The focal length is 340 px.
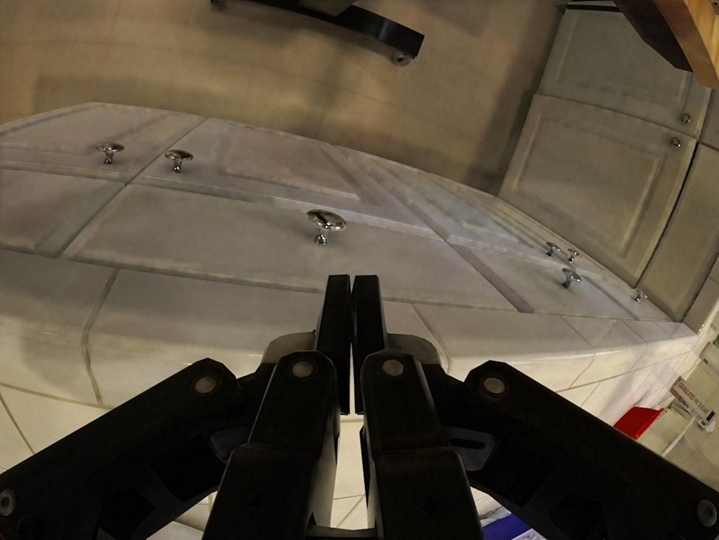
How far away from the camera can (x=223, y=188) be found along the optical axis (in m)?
0.297

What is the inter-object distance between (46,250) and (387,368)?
0.644 ft

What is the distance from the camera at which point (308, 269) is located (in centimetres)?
21.0

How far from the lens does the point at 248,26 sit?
72.1 centimetres

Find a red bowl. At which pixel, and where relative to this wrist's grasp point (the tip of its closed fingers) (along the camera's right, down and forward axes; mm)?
[640,421], offset (475, 245, 289)

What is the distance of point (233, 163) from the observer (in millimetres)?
387

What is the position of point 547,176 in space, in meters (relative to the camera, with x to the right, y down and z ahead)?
(0.584, -0.288, 0.916)

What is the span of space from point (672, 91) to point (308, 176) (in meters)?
0.926

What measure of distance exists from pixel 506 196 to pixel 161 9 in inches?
48.32

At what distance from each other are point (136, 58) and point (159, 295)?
95.1 cm

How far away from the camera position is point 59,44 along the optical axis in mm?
537

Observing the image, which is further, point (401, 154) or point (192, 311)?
point (401, 154)

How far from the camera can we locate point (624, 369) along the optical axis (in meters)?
0.280

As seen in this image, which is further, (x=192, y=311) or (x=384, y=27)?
(x=384, y=27)

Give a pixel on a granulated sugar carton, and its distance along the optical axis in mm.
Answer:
(705, 415), 489 mm

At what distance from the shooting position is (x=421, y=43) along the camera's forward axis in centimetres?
76.6

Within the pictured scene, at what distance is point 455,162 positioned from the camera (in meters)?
1.123

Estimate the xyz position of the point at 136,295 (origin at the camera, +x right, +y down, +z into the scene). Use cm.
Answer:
(-9.3, 1.1, 12.1)

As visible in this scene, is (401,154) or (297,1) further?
(401,154)
